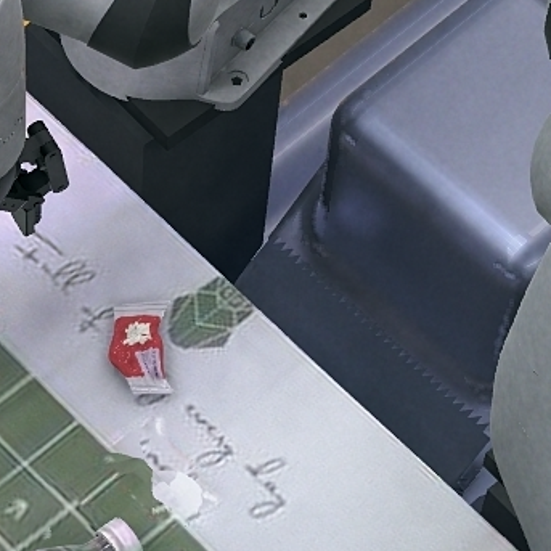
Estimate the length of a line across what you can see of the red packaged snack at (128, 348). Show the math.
Actual size ≈ 3.8 cm
Opposite edges: (109, 350), (163, 347)
Apparent size = sqrt((163 - 109)^2 + (350 - 347)^2) = 54 px
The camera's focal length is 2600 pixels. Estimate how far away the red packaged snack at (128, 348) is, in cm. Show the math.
Distance = focal length * actual size / apparent size = 2600 * 3.8 / 54 = 183.0 cm
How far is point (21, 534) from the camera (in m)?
1.741
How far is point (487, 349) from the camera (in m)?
1.912
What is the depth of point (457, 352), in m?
1.951
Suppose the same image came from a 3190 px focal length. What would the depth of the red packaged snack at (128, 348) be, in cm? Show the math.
Distance = focal length * actual size / apparent size = 3190 * 3.8 / 54 = 224.5 cm
